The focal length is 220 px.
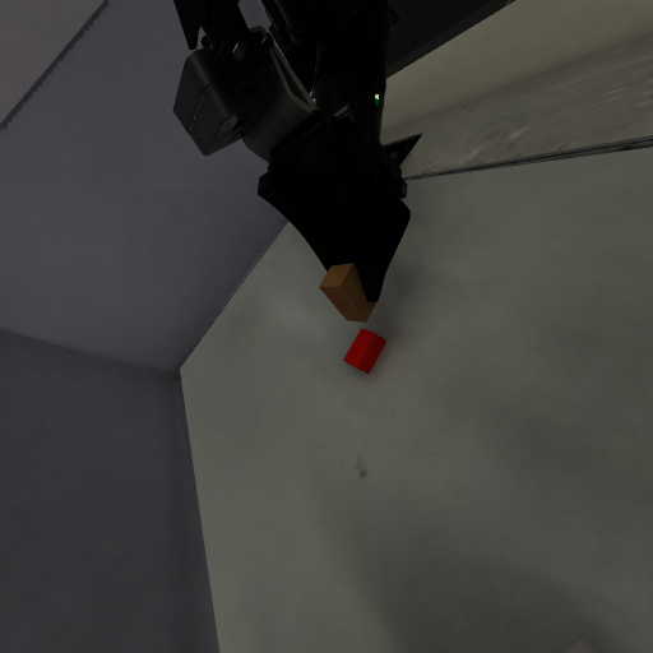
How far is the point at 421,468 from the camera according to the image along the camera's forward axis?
21.2 cm

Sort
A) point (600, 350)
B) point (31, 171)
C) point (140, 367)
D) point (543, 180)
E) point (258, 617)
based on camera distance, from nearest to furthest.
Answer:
point (600, 350), point (258, 617), point (543, 180), point (31, 171), point (140, 367)

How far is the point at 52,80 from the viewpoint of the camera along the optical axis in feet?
1.41

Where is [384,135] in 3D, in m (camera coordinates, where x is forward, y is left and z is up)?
(0.574, -0.152, 0.498)

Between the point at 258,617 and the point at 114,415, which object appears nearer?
the point at 258,617

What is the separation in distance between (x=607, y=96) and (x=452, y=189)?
0.17 metres

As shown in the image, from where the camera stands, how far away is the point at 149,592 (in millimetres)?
308

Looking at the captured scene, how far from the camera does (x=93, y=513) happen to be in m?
0.34

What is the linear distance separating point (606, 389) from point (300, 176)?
28.1cm

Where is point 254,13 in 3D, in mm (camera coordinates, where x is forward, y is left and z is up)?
(546, 179, 778)

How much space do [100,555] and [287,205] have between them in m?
0.52

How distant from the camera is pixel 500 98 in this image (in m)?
0.38

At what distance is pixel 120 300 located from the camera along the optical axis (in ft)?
2.00

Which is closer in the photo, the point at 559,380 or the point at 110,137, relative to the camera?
the point at 559,380

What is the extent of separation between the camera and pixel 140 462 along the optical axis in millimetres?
452

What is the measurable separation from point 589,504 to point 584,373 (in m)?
0.09

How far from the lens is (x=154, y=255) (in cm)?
61.4
